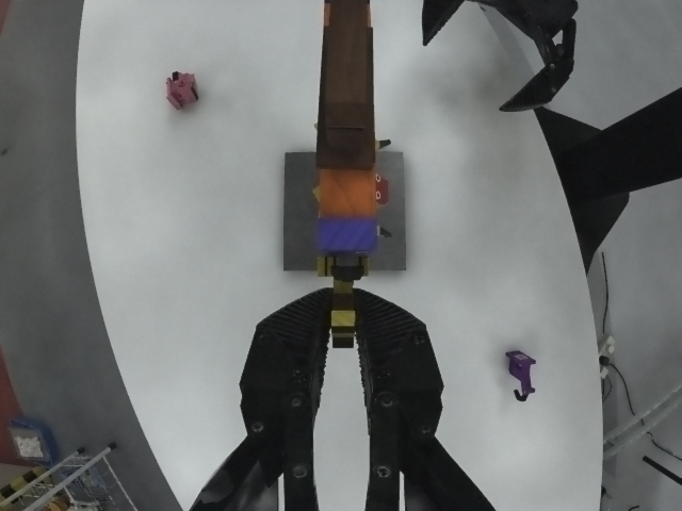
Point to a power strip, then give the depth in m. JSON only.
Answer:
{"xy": [609, 342], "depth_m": 1.079}

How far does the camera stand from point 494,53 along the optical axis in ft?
1.211

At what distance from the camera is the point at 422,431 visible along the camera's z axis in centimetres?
9.1

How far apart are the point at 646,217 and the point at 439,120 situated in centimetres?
146.3

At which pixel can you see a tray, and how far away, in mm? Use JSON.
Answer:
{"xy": [27, 430], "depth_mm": 1066}

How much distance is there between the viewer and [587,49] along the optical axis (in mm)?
1150

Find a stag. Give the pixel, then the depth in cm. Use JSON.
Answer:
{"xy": [343, 120], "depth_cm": 7.9}

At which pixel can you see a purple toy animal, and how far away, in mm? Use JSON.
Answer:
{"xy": [522, 361], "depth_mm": 320}

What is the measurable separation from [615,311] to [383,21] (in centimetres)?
142.2

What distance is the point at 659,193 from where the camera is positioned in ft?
3.690

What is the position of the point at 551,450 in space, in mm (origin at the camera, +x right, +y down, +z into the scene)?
(281, 261, 352)

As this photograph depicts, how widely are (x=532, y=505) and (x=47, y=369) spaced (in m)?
1.851

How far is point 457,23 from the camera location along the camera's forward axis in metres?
0.371

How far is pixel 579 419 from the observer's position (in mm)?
353

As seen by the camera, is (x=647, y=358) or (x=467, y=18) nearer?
(x=467, y=18)

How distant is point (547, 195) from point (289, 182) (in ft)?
0.989

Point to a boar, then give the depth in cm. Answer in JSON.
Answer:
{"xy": [179, 87], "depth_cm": 32.8}

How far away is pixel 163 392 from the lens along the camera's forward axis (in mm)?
360

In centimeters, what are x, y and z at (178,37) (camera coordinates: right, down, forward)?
(-22.2, -29.8, 37.4)

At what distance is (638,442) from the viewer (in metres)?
1.092

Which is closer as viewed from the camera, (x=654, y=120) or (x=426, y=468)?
(x=426, y=468)

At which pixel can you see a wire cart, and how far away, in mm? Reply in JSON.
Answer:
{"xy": [112, 445], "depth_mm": 1114}
